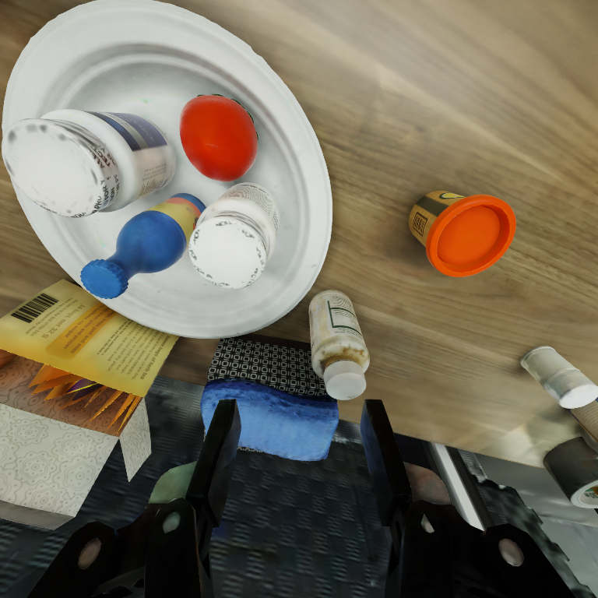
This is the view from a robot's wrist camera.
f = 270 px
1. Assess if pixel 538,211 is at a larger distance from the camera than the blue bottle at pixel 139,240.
yes
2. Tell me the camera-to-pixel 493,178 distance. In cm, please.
19.6 centimetres
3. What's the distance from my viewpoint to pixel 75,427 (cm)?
22.2 centimetres
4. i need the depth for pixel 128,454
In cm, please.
21.8 centimetres
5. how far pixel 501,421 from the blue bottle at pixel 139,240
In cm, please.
45.7 centimetres
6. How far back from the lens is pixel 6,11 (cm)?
14.9 centimetres
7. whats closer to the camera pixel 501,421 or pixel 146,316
pixel 146,316
